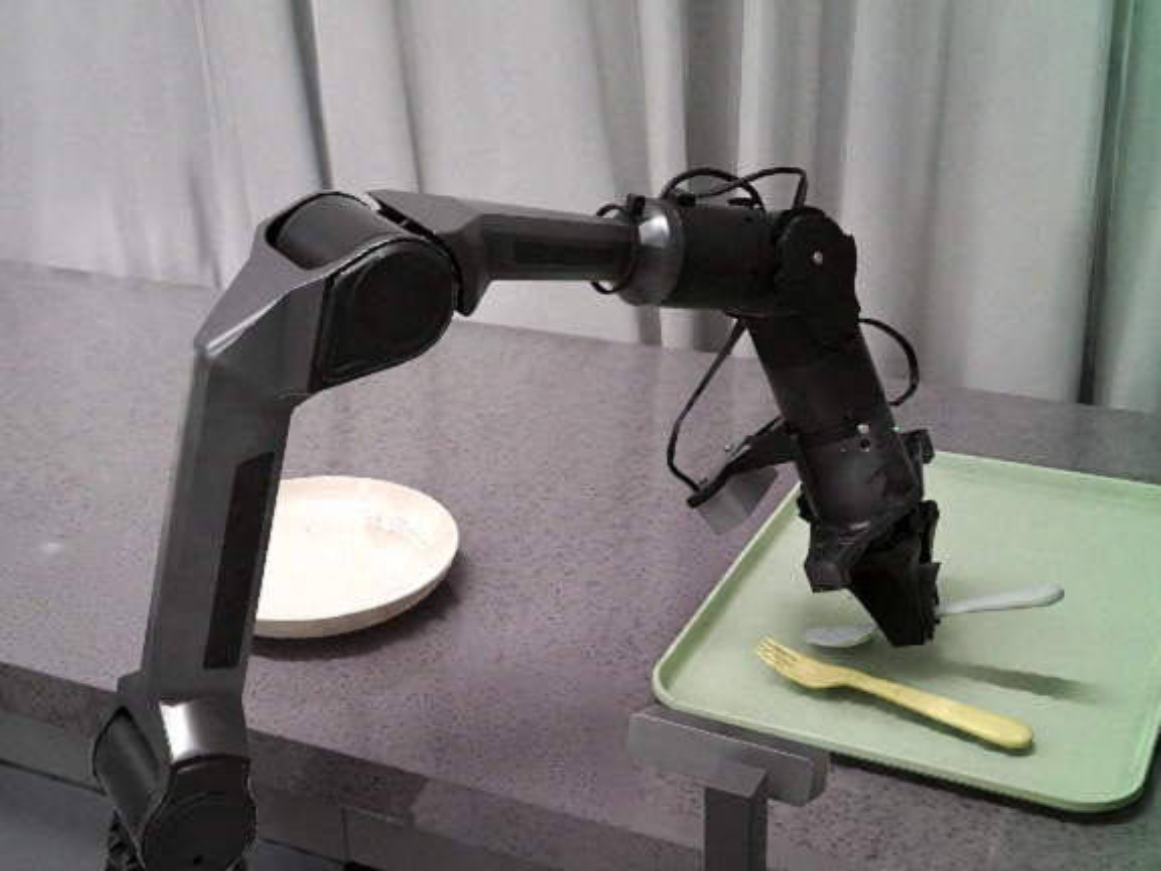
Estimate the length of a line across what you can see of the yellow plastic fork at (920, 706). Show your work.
Real size ~ 15.7 cm
Opposite edges: (756, 652), (1029, 742)
Size in the image = sqrt((1029 - 756)**2 + (742 - 652)**2) = 287 px
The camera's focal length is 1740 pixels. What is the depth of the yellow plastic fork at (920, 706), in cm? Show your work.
Distance = focal length * real size / size in the image = 1740 * 15.7 / 287 = 95.2 cm
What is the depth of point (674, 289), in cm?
89.2
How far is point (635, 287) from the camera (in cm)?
89.3
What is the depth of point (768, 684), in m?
1.01
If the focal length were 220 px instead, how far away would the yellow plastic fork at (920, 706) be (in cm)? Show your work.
Distance = focal length * real size / size in the image = 220 * 15.7 / 287 = 12.0 cm
